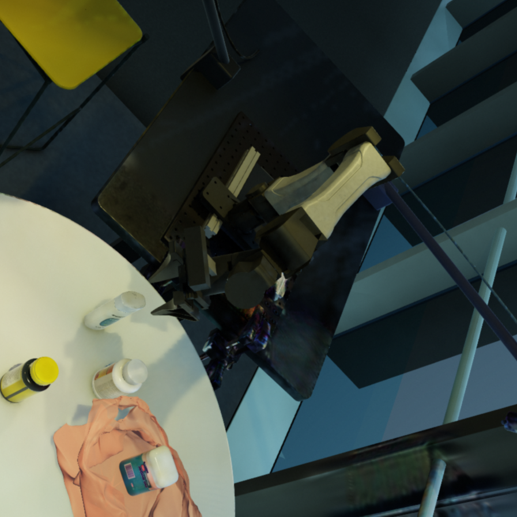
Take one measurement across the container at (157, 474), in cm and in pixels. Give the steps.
Actual size ~ 5.9 cm
Edge pixels: (142, 453), (155, 490)
Size in the image = sqrt((155 - 142)**2 + (490 - 453)**2) = 39 px
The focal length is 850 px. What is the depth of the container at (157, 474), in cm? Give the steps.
Distance from the camera = focal length * actual size / size in the image = 850 * 5.9 / 39 = 128.6 cm
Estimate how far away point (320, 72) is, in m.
2.251
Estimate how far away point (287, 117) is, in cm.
208.0
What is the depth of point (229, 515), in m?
1.476
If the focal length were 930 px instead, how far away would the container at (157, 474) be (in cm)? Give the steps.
Distance from the camera = focal length * actual size / size in the image = 930 * 5.9 / 39 = 140.7 cm
